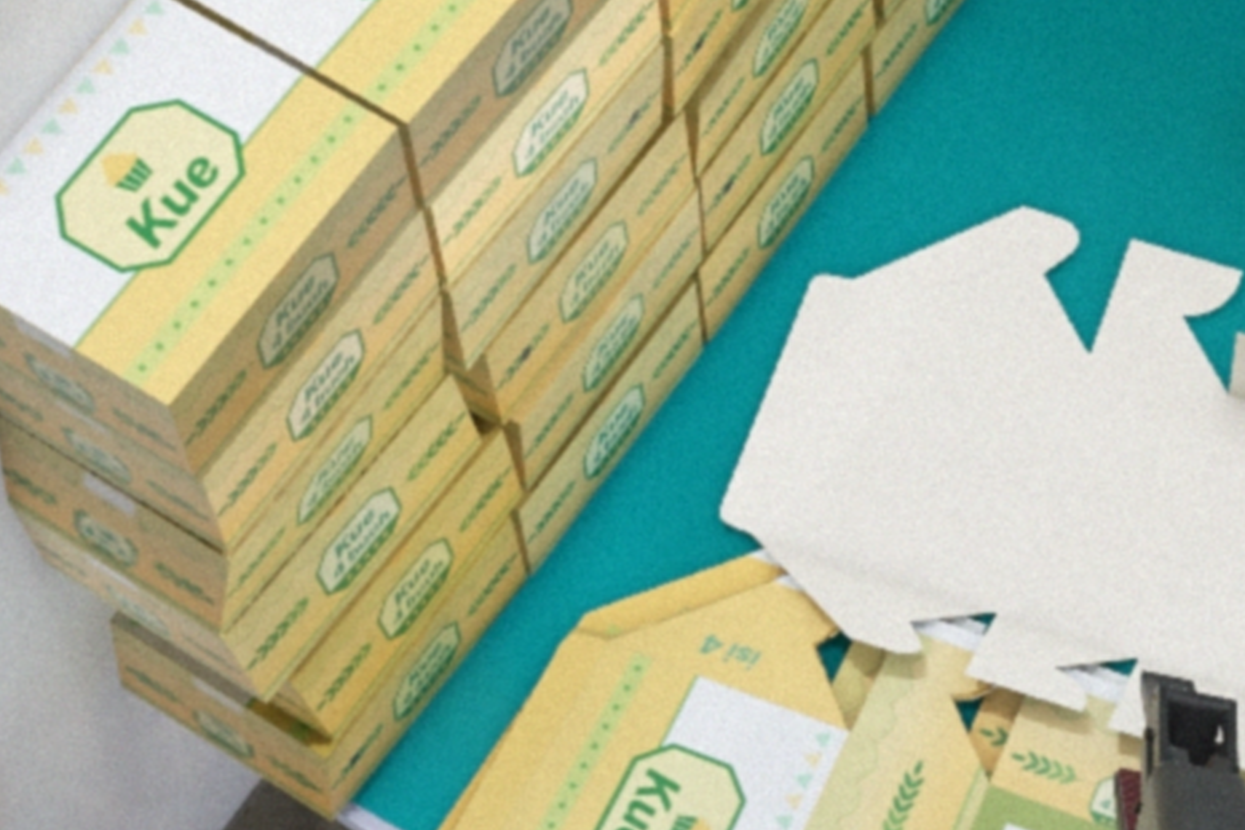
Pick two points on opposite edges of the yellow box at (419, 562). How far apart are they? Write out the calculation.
True span: about 14.9 cm
Endpoints: (308, 724), (505, 438)
Span in the image = sqrt((505 - 308)^2 + (724 - 438)^2) = 347 px
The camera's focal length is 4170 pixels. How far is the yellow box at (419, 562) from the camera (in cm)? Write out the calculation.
Distance from the camera = focal length * true span / span in the image = 4170 * 14.9 / 347 = 179.1 cm
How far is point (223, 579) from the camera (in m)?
1.65
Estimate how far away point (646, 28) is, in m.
1.72
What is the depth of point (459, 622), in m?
1.87
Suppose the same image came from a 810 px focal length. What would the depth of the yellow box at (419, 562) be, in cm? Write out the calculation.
Distance from the camera = focal length * true span / span in the image = 810 * 14.9 / 347 = 34.8 cm
